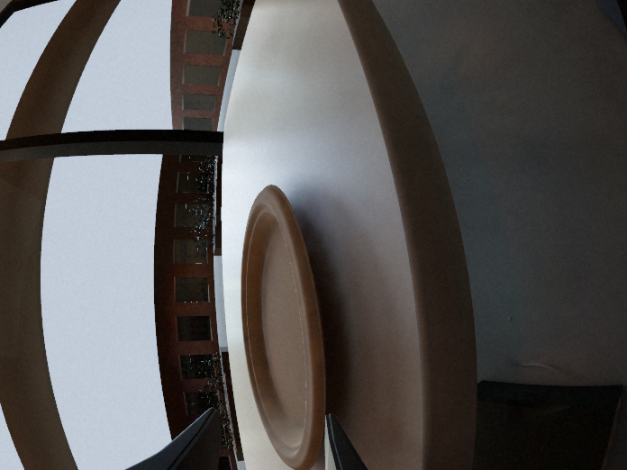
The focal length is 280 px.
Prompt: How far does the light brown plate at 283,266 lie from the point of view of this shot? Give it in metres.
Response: About 0.215 m.

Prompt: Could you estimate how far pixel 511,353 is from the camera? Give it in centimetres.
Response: It's roughly 64.3 cm from the lens.

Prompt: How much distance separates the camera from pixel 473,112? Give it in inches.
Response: 30.7 in or so.

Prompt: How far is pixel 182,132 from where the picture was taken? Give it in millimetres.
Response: It's 920 mm away.

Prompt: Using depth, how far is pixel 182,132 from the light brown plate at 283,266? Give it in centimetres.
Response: Estimated: 94.4 cm.

